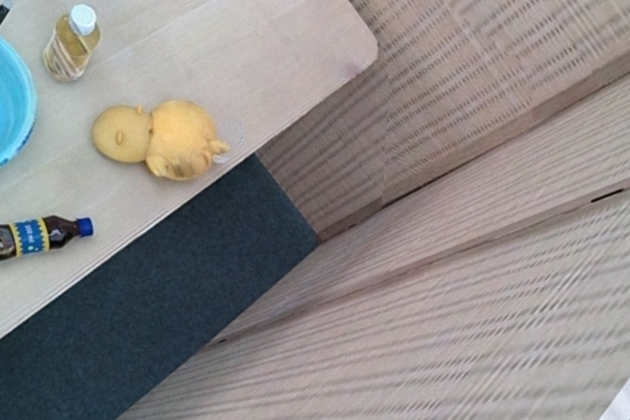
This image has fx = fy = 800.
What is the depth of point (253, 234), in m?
2.256
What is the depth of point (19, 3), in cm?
132.6
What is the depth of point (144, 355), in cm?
203.9
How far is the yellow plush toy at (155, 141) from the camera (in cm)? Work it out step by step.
Physical size ≈ 19.3 cm
Opposite edges: (97, 147), (216, 136)
Size in pixels = √((216 − 97)² + (147 − 136)²) = 120 px
Distance = focal length × physical size / size in pixels = 800 × 19.3 / 120 = 128.7 cm
